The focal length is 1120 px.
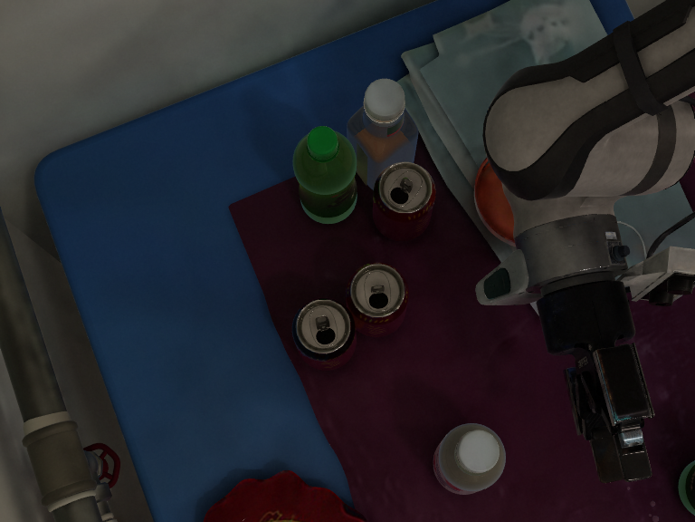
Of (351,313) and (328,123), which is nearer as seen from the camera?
(351,313)

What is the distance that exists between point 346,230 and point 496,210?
0.169 m

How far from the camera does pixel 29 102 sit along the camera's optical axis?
3.819 ft

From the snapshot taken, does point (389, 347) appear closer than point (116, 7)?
No

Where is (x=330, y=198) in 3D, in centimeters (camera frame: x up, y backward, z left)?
(6.4, -116.3, 1.7)

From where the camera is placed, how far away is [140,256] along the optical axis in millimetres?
1266

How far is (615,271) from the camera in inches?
37.21

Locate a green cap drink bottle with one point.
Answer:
(334, 188)

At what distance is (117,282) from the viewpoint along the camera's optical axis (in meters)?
1.260

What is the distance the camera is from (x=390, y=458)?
3.980ft

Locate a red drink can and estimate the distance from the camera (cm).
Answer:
(375, 286), 114.1 cm

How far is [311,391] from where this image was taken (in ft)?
4.033

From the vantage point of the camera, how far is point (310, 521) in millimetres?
1199

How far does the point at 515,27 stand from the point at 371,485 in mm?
544

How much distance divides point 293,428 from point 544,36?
528mm

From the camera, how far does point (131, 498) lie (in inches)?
61.29

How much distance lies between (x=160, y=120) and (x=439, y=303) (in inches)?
15.11

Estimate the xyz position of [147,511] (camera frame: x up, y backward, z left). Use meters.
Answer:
(-0.365, -1.639, 0.291)
